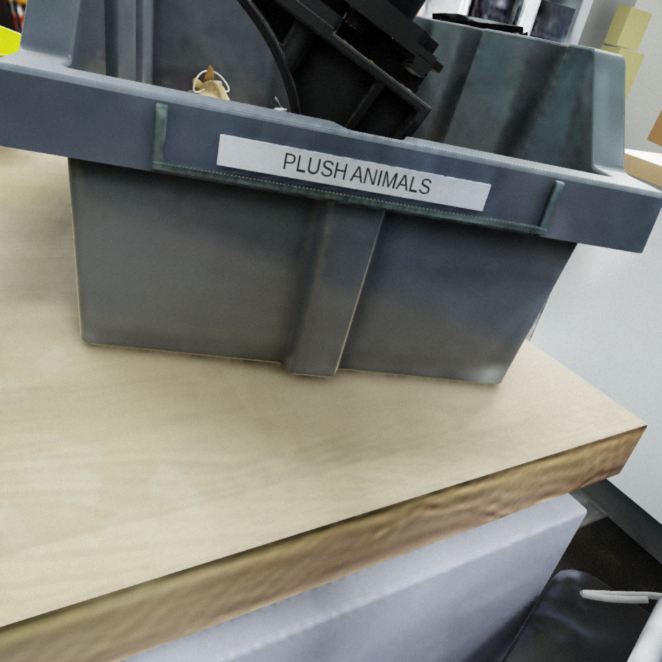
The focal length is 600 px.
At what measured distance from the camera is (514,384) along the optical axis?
13.32 inches

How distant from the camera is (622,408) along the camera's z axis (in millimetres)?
342

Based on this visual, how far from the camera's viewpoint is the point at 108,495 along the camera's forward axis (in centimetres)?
20.7

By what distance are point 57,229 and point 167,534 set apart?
26.1cm

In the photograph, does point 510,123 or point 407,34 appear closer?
point 407,34

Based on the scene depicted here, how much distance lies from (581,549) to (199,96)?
1.59 metres

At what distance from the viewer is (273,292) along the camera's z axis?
27.7 cm

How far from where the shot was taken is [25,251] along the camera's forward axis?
0.35 metres

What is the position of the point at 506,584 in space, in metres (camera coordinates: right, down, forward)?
(0.096, 0.138, 0.327)

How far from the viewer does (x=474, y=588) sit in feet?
1.00

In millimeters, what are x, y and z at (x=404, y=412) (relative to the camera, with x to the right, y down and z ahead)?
(36, 39, 291)

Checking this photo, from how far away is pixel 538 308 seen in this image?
0.999 ft

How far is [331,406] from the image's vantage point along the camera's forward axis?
282mm

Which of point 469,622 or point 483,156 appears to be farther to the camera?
point 469,622

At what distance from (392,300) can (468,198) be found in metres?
0.07

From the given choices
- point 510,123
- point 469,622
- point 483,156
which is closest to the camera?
point 483,156

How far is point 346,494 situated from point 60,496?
103 mm

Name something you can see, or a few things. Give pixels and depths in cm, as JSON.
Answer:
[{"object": "tan plush cow", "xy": [217, 90], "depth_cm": 46.8}]
